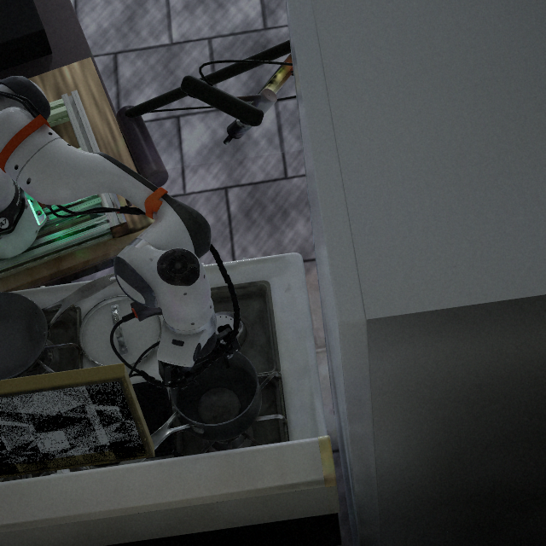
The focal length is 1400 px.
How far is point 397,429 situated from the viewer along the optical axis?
2.161 m

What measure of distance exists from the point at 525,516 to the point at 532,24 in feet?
2.952

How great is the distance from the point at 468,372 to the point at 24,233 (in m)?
1.308

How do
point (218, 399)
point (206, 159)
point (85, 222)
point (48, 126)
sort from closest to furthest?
point (48, 126), point (218, 399), point (85, 222), point (206, 159)

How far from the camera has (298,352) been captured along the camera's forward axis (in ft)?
9.052

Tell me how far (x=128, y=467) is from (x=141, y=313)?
0.888 ft

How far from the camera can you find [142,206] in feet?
7.902

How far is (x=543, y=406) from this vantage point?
2149mm

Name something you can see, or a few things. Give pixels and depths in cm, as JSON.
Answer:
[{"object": "grate", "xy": [271, 417], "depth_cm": 265.5}]

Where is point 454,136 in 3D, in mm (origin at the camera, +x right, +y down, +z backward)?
(264, -198, -2030)

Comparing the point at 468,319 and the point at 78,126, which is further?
the point at 78,126

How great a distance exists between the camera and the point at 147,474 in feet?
7.693

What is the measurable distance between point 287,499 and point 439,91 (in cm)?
76.5

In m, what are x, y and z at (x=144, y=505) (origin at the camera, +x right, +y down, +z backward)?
(-0.213, 0.386, -2.317)

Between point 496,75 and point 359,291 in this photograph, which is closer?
point 359,291

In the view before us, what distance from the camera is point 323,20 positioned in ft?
7.142

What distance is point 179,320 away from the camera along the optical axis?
91.86 inches

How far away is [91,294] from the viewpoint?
9.027 ft
